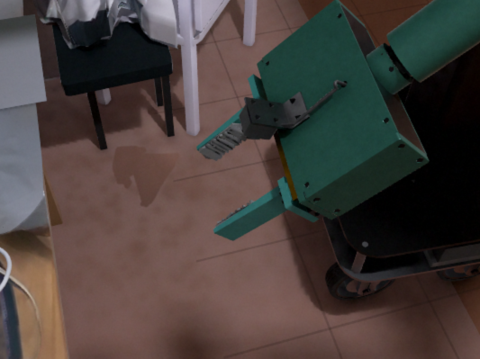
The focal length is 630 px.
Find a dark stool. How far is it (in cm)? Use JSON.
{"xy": [98, 67], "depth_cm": 148.3}
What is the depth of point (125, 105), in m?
1.98
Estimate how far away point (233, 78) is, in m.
2.06
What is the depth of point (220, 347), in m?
1.52
